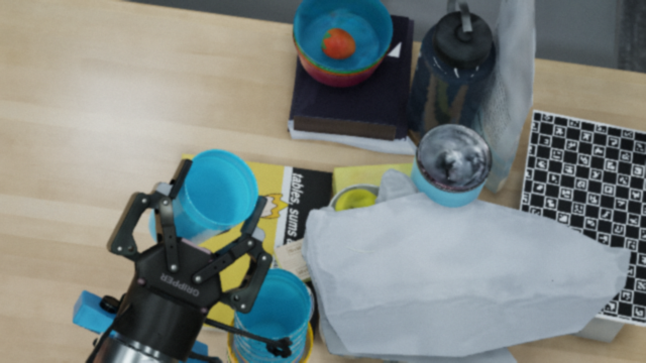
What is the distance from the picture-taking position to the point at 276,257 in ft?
5.583

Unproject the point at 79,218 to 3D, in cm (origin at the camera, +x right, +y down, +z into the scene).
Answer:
(-30.0, 4.5, 172.4)

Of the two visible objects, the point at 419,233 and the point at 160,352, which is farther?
the point at 419,233

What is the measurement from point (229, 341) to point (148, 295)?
221mm

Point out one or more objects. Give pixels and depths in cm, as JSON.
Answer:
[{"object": "white crumpled sheet", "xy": [501, 260], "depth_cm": 161.4}, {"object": "light blue tumbler", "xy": [438, 163], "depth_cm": 160.4}]

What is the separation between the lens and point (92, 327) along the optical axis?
1.291 m

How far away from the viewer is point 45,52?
1.826 m

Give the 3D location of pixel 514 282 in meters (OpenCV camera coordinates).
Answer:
(0.220, 0.117, 1.607)

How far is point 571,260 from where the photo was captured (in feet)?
5.333

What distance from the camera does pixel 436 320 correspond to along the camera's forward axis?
1.599 metres

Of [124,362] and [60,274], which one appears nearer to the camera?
[124,362]

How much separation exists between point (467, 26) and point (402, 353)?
386 millimetres

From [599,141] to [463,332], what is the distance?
0.306m

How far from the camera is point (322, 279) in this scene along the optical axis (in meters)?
1.609

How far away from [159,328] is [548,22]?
2.094 m

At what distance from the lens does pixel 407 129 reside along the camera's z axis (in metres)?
1.795

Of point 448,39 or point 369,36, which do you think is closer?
point 448,39

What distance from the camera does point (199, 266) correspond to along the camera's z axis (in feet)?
4.106
